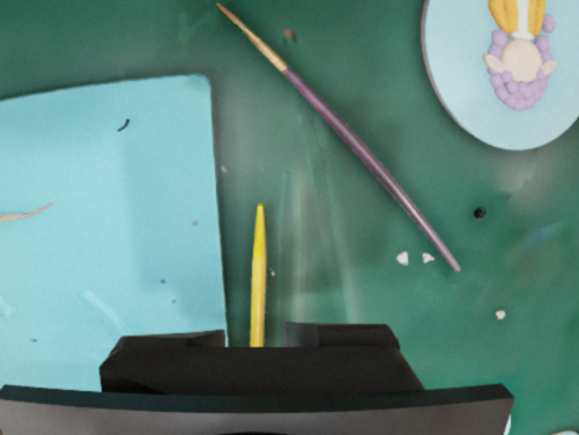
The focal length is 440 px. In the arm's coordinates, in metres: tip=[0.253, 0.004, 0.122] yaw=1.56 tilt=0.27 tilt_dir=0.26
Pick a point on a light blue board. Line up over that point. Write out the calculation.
Light blue board: at (59, 315)
Spot straight below the gripper: (249, 299)
Error right in the picture: about -0.090 m
Error up in the picture: about 0.002 m
Picture right, in the arm's axes = (cos(yaw), sin(yaw)) = (cos(1.56), sin(1.56)) = (0.011, 1.000)
Picture up, in the arm's axes = (-sin(yaw), cos(yaw)) = (-1.000, 0.011)
Move = error right * picture right + error up * picture up = -0.090 * (0.011, 1.000) + 0.002 * (-1.000, 0.011) = (-0.003, -0.090) m
Goal = tip + move = (0.253, 0.004) + (-0.003, -0.090) = (0.250, -0.086) m
Distance to move = sqrt((-0.003)^2 + (-0.090)^2) = 0.090 m
Lined up before the move (within 0.02 m)? 0.090 >= 0.02, so no
